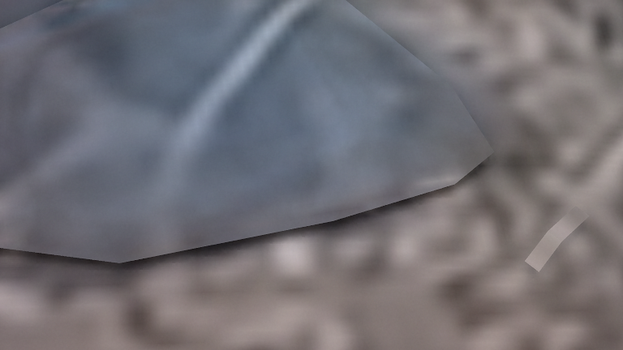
[request] Which is the far one, point (262, 210) or point (552, 77)? Use a full sentence.
[reply] Checking point (262, 210) against point (552, 77), the farther from the camera turns out to be point (552, 77).
[request] At what distance from the camera does point (529, 232) appear? A rough figure will do. Use a full sentence.
[reply] Seen from the camera, point (529, 232) lies at a depth of 23 centimeters.
[request] What's the distance from my viewpoint to point (123, 174)? A rough figure will do. Use a full sentence.
[reply] Point (123, 174) is at a depth of 21 centimeters.
[request] is point (70, 320) closer than 11 centimeters to the camera
Answer yes or no.
[reply] no
[request] Tell me the distance between the camera and point (272, 106). A rough figure will do. Use a full sentence.
[reply] From where the picture was taken, point (272, 106) is about 23 centimeters away.
[request] So how far away from us is point (492, 345) in this picture? A rough figure will do. Use a full sentence.
[reply] Point (492, 345) lies at roughly 21 centimeters from the camera.
